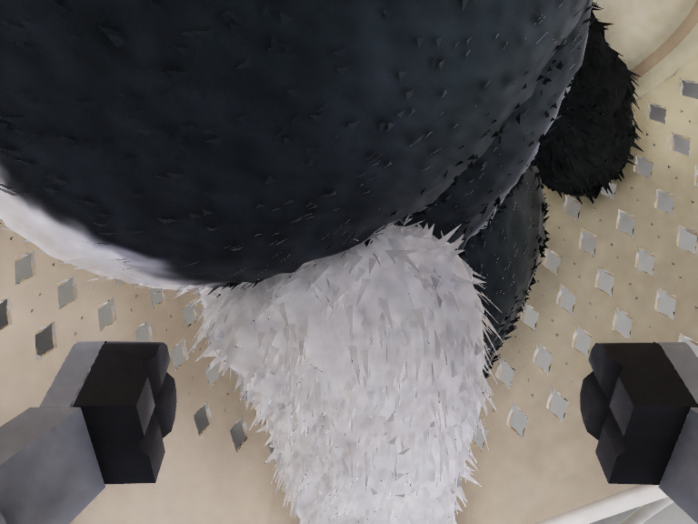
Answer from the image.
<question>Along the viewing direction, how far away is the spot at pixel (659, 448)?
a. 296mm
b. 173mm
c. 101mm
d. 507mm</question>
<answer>c.</answer>
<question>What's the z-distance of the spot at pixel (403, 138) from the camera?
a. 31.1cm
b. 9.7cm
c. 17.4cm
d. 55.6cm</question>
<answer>b.</answer>
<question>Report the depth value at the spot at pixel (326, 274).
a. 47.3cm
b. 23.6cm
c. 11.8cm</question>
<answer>c.</answer>
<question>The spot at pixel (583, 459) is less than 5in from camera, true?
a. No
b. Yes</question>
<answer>a.</answer>
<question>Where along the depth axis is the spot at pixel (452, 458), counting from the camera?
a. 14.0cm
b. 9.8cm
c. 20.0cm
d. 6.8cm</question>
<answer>a.</answer>
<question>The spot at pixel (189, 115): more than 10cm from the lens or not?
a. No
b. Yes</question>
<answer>a.</answer>
